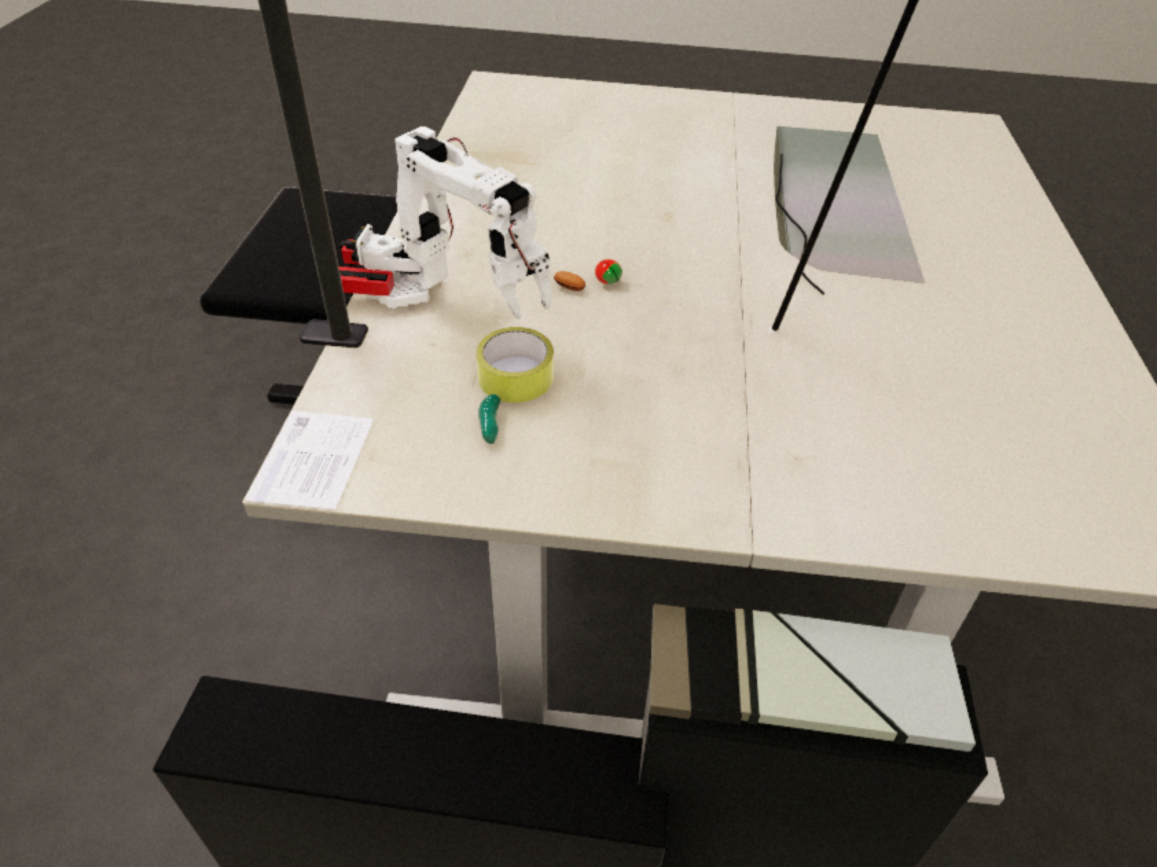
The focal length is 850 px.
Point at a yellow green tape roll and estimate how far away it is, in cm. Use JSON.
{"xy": [526, 356], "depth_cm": 114.6}
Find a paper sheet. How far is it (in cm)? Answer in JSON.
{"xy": [289, 477], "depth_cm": 97.2}
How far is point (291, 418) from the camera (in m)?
1.041
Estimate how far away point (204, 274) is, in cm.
247.4
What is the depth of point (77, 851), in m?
1.335
